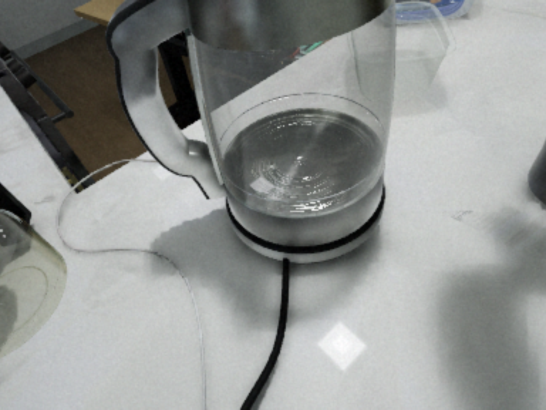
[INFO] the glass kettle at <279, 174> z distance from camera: 24.3 centimeters
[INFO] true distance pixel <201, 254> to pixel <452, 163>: 27.6 centimeters
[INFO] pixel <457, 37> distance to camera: 54.0 centimeters
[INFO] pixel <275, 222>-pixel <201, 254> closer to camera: pixel <275, 222>
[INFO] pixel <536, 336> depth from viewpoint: 26.2 centimeters
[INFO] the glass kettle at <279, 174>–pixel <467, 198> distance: 20.7 centimeters
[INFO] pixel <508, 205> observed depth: 33.7 centimeters
